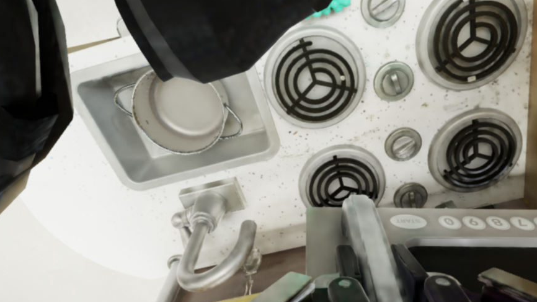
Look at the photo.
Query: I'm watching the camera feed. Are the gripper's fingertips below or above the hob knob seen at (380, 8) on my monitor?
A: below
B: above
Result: A: below
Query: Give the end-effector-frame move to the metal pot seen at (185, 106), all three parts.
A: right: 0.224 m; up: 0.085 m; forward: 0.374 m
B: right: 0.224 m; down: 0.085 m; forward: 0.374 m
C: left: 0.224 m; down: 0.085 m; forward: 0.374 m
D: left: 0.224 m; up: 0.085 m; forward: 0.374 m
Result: D: left: 0.224 m; up: 0.085 m; forward: 0.374 m
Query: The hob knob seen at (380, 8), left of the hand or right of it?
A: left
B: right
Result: B: right
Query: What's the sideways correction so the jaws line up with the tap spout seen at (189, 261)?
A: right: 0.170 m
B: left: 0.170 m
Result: B: left: 0.170 m
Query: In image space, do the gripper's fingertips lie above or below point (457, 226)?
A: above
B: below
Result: B: below
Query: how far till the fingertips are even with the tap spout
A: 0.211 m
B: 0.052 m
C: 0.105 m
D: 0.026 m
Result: A: 0.211 m
